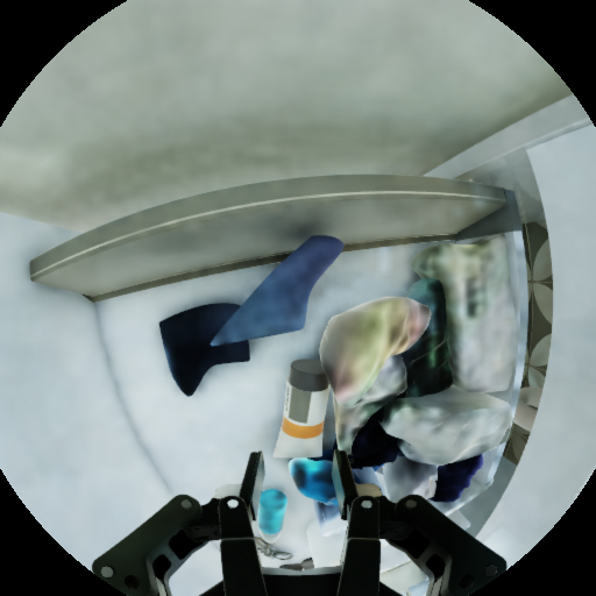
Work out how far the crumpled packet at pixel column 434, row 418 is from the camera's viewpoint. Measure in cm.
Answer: 12.3
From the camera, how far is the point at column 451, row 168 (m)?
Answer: 0.129
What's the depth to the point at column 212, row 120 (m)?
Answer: 0.085
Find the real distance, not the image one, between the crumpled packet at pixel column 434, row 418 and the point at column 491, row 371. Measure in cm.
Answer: 6.7
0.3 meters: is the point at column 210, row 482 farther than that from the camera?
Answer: No.
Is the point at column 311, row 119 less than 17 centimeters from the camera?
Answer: Yes.
